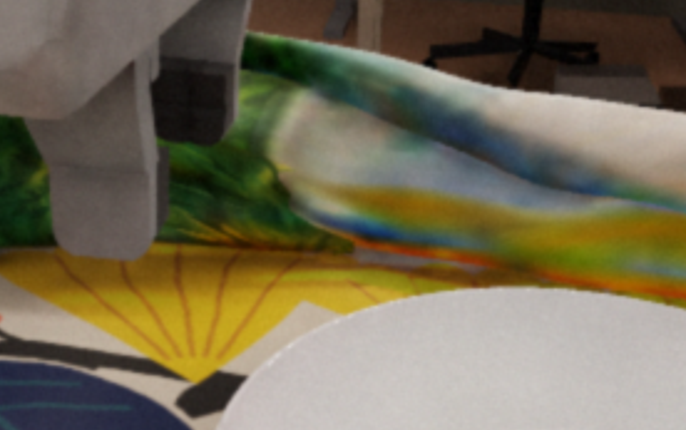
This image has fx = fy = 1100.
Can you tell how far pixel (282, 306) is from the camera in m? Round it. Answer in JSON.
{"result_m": 0.43}

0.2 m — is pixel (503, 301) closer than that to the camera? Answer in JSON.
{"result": false}

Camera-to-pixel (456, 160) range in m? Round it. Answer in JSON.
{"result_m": 0.48}

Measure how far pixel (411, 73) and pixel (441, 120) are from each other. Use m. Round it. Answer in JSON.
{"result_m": 0.03}

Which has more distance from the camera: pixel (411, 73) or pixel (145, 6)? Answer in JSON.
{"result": "pixel (411, 73)"}

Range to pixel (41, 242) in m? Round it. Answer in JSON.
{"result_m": 0.47}

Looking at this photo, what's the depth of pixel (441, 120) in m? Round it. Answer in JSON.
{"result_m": 0.49}

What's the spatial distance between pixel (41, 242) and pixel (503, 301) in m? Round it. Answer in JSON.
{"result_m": 0.21}

